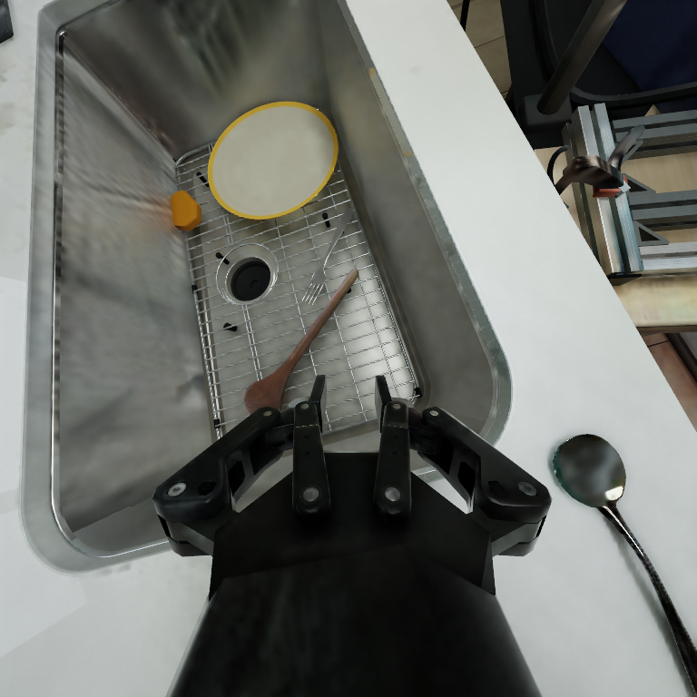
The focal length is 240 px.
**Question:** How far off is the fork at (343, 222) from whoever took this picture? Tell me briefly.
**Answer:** 45.0 cm, roughly.

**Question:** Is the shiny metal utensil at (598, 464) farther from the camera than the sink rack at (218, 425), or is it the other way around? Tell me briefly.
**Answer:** Looks like the sink rack.

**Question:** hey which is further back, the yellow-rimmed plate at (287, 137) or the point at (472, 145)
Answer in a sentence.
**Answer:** The yellow-rimmed plate at (287, 137), it's more distant.

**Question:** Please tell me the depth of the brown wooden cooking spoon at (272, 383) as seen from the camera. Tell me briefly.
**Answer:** 41.5 cm.

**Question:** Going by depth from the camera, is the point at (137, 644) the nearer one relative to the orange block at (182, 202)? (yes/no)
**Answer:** Yes

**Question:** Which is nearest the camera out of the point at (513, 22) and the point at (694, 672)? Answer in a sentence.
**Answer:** The point at (694, 672) is closer to the camera.

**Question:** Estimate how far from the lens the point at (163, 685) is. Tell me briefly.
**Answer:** Close to 16.9 cm.

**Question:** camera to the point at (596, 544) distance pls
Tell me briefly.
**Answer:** 14.9 cm or so.

